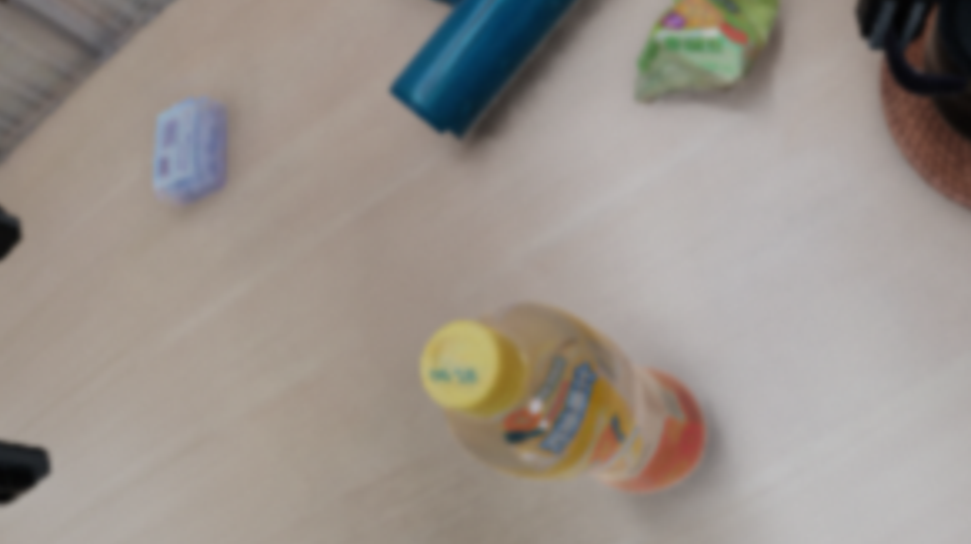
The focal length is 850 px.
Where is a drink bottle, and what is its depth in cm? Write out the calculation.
Position in the image: (625, 402)
Opposite edges: (552, 480), (610, 338)
Apparent size = sqrt((610 - 552)**2 + (480 - 338)**2) = 153 px
Real size ~ 5.8 cm
Depth = focal length * real size / apparent size = 850 * 5.8 / 153 = 32.2 cm
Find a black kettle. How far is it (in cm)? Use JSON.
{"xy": [959, 88], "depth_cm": 34.9}
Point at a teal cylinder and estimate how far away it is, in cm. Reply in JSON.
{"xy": [475, 78], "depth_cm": 54.4}
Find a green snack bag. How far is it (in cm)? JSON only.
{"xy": [715, 15], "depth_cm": 48.0}
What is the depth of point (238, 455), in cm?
60.2
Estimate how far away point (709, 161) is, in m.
0.50
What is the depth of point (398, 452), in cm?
53.7
